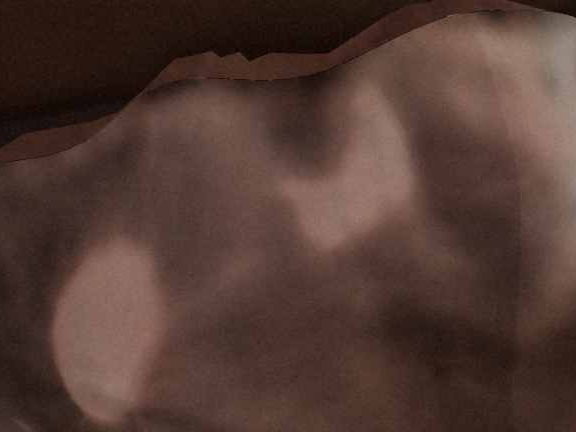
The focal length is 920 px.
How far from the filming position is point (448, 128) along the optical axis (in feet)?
0.25

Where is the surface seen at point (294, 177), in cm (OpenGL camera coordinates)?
(0.1, 0.3, -8.1)

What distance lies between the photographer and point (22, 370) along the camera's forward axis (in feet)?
0.29

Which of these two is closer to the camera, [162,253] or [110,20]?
[162,253]

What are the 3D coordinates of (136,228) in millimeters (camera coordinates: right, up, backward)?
(-13, -1, -80)

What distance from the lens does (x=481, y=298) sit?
77 millimetres

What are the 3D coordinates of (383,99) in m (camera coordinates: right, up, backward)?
(0.008, 0.010, -0.080)

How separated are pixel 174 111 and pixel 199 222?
0.034ft

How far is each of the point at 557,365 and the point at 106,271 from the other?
4.0 centimetres

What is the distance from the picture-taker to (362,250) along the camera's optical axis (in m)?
0.08

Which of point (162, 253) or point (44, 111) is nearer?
point (162, 253)

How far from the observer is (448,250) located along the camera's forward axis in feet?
0.25

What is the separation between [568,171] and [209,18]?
2.72 inches

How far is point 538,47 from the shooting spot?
7.7 centimetres

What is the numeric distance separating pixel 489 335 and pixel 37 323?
0.04 meters

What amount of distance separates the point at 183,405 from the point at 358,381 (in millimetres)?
16

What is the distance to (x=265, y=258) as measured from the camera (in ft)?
0.26

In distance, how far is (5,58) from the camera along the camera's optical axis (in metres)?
0.13

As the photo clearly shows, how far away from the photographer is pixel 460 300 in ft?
0.25

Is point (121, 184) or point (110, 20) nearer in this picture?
point (121, 184)
